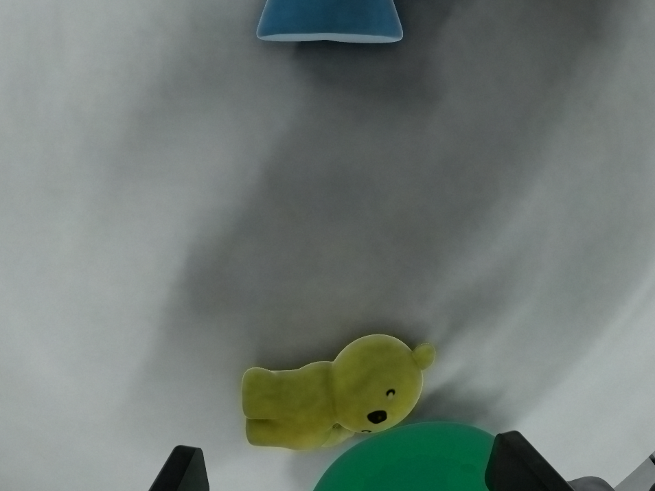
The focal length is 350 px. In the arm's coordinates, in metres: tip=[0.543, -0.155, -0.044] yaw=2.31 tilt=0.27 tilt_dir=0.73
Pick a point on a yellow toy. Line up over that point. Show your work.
Yellow toy: at (309, 400)
Going straight down, the gripper lands at: (340, 367)
Error right in the picture ≈ -0.011 m
Error up in the picture ≈ -0.014 m
Picture right, in the arm's axes = (cos(yaw), sin(yaw)) = (cos(2.31), sin(2.31)) = (-0.674, 0.739)
Picture up, in the arm's axes = (-sin(yaw), cos(yaw)) = (-0.739, -0.674)
Move = error right × picture right + error up × picture up = -0.011 × (-0.674, 0.739) + (-0.014) × (-0.739, -0.674) = (0.018, 0.001) m
Goal = tip + move = (0.543, -0.155) + (0.018, 0.001) = (0.561, -0.154) m
Distance to move = √(0.018² + 0.001²) = 0.018 m
Lined up before the move (within 0.02 m)? 0.018 < 0.02, so yes
